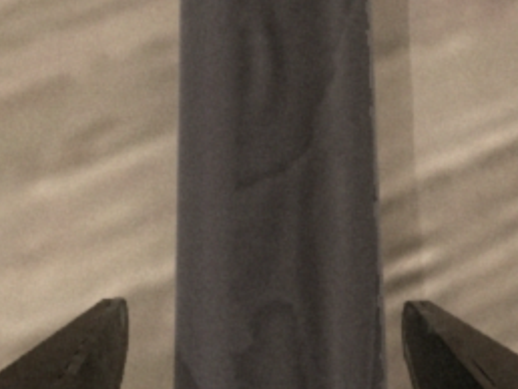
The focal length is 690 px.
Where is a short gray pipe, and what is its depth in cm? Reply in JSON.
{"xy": [272, 325], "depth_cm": 7.7}
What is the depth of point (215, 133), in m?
0.084
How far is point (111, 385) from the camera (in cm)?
7.7
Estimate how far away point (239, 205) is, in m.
0.080
